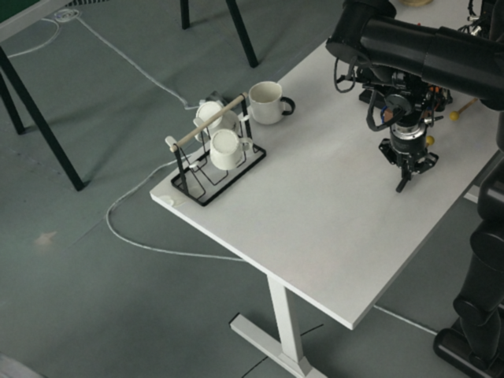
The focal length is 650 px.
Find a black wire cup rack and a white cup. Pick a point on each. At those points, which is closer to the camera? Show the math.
Black wire cup rack: pixel (182, 172), depth ≈ 149.8 cm
White cup: pixel (264, 100), depth ≈ 173.2 cm
Compare the depths: 149.8 < 173.2
Answer: black wire cup rack
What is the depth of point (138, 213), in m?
2.56
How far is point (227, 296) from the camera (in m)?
2.25
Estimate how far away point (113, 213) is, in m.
2.58
